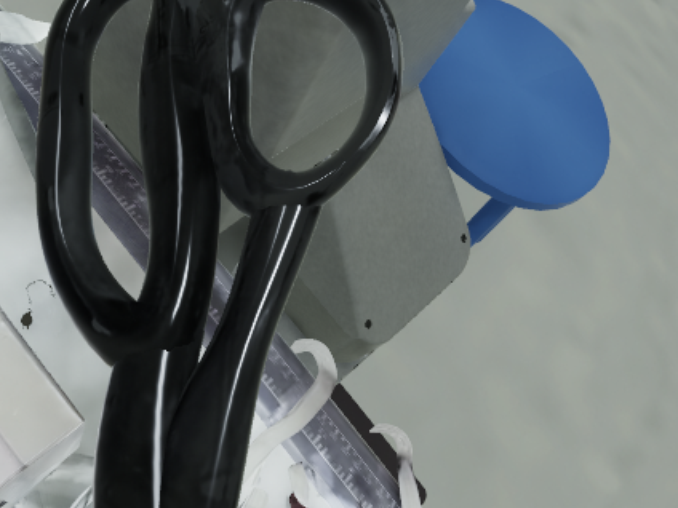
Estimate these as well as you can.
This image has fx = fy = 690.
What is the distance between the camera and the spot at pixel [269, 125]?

Its depth is about 326 mm.

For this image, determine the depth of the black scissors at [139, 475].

It's roughly 103 mm from the lens.

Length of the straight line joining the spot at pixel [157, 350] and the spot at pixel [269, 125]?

I get 231 mm.

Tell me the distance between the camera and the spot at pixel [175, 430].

Roughly 105 mm from the viewpoint.

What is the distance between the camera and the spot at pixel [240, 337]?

Close to 107 mm.

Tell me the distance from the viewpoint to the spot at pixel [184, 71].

The spot at pixel [184, 71] sits about 123 mm away.

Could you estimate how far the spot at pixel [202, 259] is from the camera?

It's 113 mm away.

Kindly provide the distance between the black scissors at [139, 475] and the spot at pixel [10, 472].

It comes to 116 mm.

